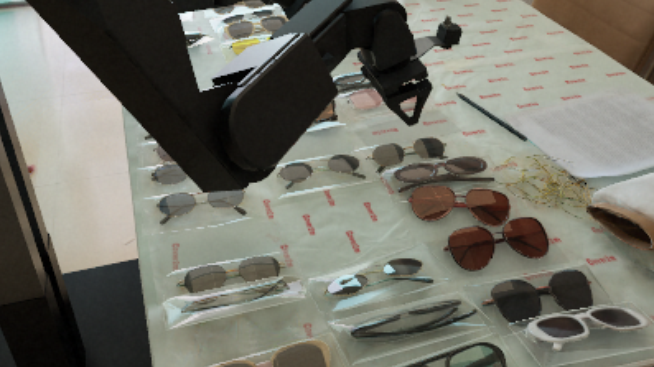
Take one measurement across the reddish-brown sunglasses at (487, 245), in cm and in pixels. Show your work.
True span: about 13.8 cm
Edges: (449, 253), (546, 234)
Apparent span = sqrt((546 - 449)^2 + (253 - 234)^2) = 99 px
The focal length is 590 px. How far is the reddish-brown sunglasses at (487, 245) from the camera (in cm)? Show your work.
Depth = focal length * true span / apparent span = 590 * 13.8 / 99 = 82.2 cm
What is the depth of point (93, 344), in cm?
125.3
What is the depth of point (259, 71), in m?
0.574
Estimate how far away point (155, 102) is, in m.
0.519
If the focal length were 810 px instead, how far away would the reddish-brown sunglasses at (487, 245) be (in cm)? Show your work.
Depth = focal length * true span / apparent span = 810 * 13.8 / 99 = 112.9 cm
